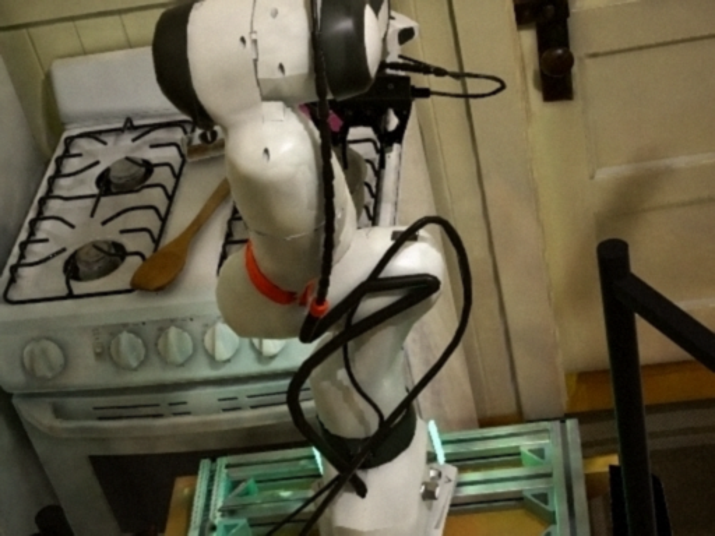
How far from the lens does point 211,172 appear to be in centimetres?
224.0

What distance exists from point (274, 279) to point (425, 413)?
770mm

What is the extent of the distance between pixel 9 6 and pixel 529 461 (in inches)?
48.07

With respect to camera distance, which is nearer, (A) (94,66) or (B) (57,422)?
(B) (57,422)

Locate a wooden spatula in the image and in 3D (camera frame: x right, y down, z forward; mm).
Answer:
[159,272], at (-291, 7, 2048)

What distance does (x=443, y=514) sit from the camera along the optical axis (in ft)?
5.53

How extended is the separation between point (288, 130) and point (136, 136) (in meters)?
1.16

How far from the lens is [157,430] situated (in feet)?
6.67

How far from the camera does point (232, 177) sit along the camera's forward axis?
1317mm

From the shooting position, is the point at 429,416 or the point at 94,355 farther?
the point at 429,416

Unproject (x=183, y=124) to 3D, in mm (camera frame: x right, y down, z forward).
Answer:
(-299, -247, 2391)

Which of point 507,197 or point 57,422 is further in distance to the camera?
point 507,197

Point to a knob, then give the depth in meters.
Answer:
(127,346), 2.003 meters

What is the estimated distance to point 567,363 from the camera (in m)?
3.01

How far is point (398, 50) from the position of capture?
2.34 meters

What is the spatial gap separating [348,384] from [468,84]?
97.7 cm

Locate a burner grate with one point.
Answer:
(41, 205)

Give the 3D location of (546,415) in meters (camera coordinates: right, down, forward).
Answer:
(0.398, 0.310, 2.923)

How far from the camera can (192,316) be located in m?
2.00

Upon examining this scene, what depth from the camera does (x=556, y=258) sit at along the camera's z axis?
9.278 feet
